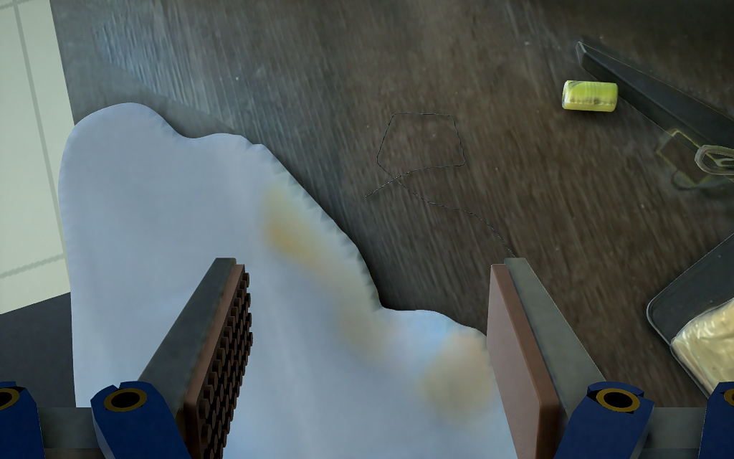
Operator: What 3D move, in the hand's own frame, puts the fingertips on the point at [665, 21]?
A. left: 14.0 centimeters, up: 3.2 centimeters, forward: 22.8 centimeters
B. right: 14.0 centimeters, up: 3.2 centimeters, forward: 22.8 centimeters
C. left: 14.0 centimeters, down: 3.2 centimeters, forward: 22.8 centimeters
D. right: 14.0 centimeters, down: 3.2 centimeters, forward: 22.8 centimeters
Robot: B
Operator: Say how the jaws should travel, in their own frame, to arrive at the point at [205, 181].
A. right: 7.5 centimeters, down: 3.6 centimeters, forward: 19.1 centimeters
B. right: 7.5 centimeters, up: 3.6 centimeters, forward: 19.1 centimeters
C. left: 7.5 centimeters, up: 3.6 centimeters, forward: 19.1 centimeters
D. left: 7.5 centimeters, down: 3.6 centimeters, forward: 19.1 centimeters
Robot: D
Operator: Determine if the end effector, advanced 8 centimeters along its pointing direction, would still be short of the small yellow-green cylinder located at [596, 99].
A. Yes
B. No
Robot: A
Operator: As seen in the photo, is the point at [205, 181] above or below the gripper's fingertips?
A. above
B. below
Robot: A
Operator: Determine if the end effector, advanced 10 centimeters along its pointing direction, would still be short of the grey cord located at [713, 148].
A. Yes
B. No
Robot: A
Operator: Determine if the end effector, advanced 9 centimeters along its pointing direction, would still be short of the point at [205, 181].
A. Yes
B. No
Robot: A
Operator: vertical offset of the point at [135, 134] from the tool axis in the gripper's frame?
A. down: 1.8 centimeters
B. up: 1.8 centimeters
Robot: A
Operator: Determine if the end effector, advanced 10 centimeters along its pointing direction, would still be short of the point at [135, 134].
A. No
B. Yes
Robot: B
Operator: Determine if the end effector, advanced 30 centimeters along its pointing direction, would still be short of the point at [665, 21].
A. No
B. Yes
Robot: A
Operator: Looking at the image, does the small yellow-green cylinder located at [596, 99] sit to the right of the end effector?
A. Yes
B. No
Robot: A
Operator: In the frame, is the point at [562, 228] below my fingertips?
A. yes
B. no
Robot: B
